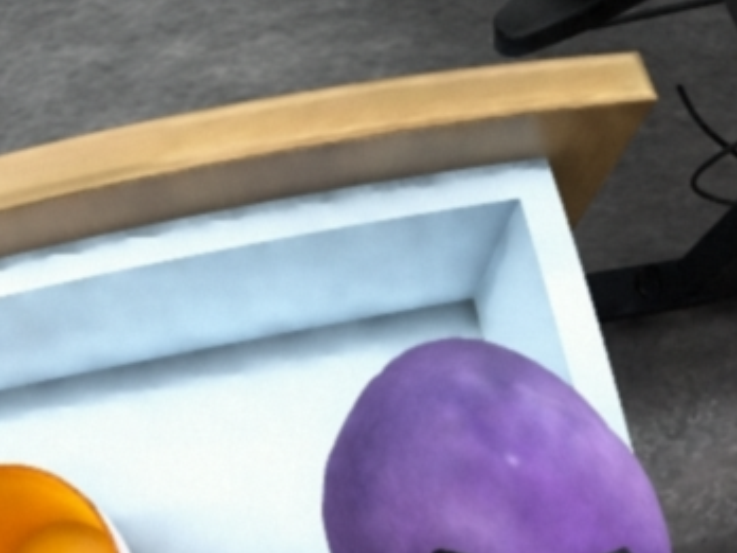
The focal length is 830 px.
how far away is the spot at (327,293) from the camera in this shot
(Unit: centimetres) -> 30.6 centimetres
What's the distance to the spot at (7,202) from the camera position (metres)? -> 0.222 metres
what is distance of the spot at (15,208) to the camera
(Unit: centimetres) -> 22.3 centimetres
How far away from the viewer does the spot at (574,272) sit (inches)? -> 9.9 inches
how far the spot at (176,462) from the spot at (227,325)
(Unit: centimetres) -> 5.9 centimetres
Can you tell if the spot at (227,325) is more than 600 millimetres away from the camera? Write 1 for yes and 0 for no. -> 0
